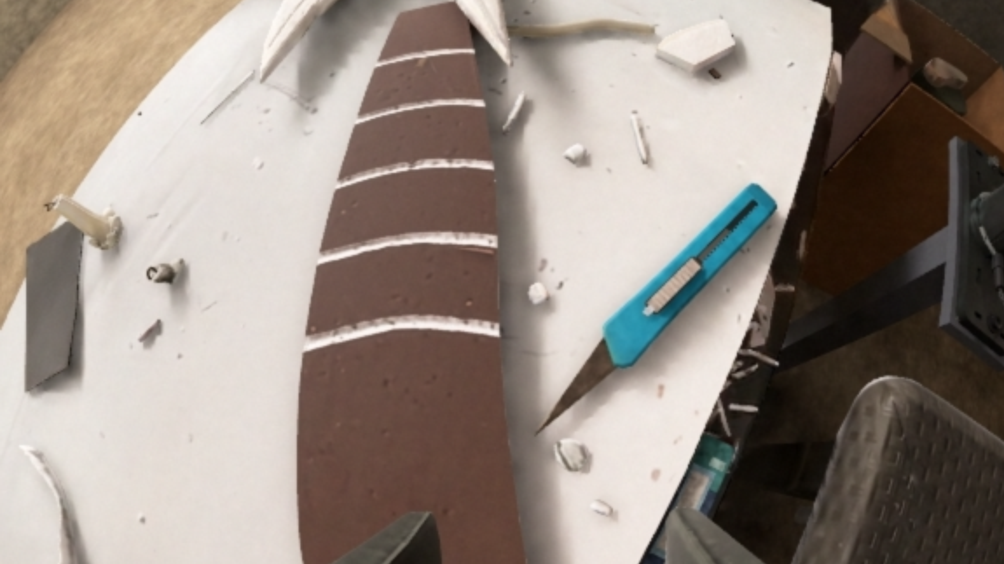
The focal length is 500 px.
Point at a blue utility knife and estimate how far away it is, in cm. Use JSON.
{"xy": [737, 219], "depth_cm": 27.3}
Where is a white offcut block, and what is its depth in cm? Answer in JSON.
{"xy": [716, 39], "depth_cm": 32.1}
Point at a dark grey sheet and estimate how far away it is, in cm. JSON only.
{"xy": [51, 252], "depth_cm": 23.5}
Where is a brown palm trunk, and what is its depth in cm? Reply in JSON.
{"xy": [426, 449], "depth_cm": 21.7}
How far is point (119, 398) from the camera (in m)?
0.218
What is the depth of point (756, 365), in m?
0.275
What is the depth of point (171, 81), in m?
0.289
